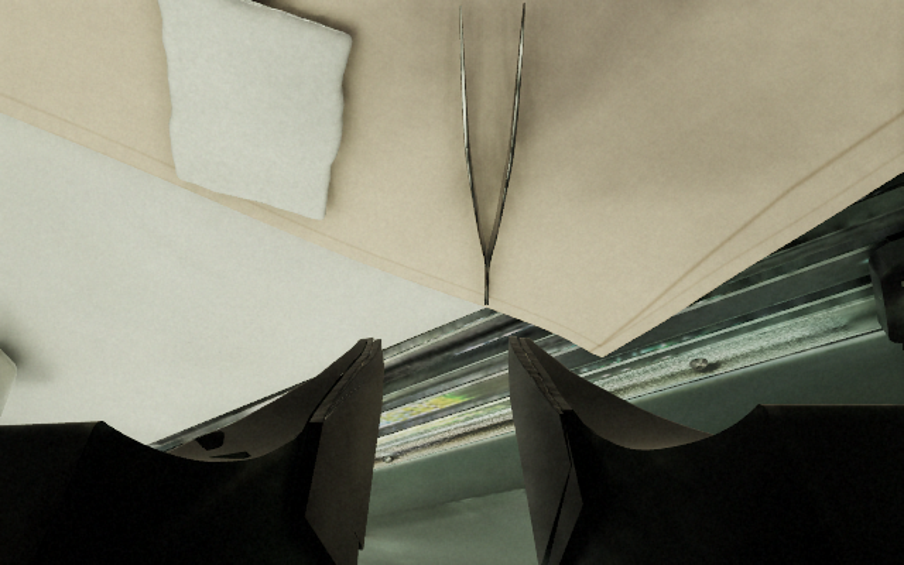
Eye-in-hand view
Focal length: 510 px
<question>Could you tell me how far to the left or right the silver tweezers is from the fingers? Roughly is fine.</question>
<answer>2 cm to the right.</answer>
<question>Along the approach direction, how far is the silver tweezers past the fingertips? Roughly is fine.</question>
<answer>6 cm.</answer>
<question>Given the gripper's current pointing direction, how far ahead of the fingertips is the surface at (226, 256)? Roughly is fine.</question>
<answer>8 cm.</answer>
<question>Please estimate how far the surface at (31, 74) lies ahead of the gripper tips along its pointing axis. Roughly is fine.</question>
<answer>8 cm.</answer>
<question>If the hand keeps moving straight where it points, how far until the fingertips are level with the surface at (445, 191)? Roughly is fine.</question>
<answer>7 cm.</answer>
